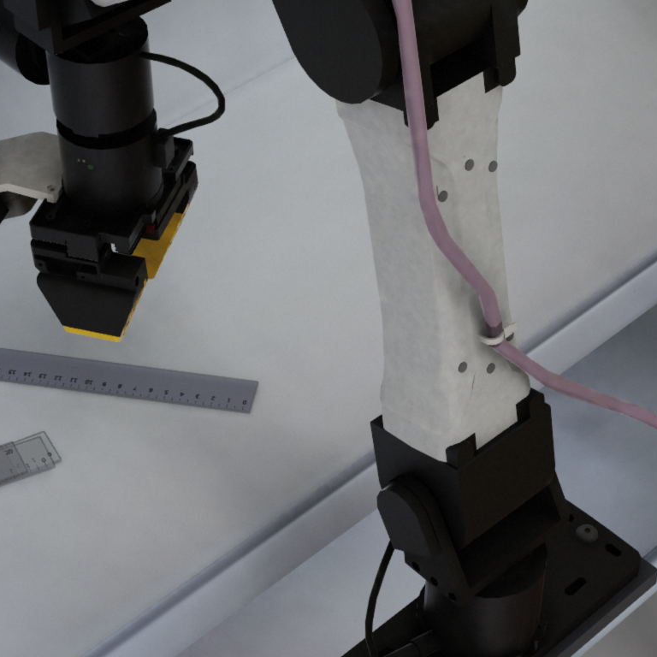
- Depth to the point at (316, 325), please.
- 123.4cm
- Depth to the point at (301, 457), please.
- 114.9cm
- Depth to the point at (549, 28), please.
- 148.5cm
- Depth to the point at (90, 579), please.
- 108.0cm
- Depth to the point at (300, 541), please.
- 111.9cm
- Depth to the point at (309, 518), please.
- 112.0cm
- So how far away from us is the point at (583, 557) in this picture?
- 105.4cm
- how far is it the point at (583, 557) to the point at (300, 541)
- 17.1cm
